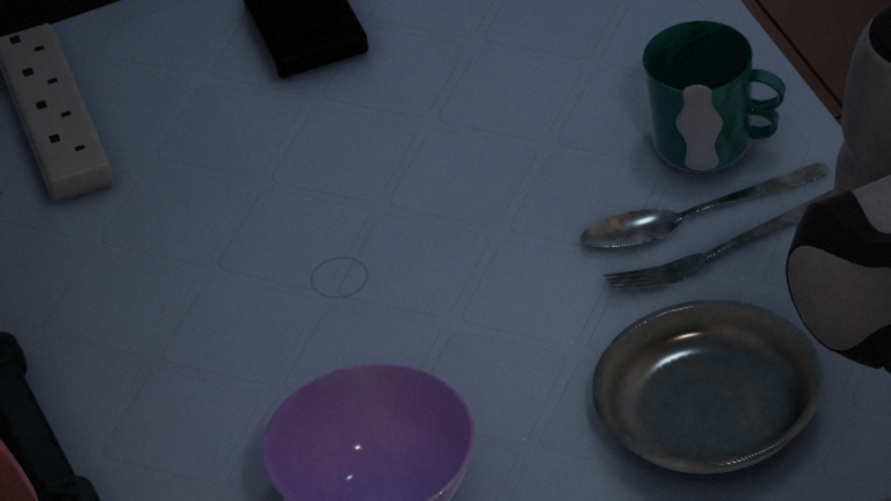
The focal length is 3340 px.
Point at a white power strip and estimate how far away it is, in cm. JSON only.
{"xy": [42, 93], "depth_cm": 274.8}
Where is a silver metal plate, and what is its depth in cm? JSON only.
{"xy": [753, 383], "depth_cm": 246.8}
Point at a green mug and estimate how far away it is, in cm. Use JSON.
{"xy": [689, 95], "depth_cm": 256.4}
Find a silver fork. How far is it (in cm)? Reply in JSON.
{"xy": [679, 270], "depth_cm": 256.1}
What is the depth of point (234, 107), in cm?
275.2
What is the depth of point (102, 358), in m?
2.559
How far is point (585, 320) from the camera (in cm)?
253.6
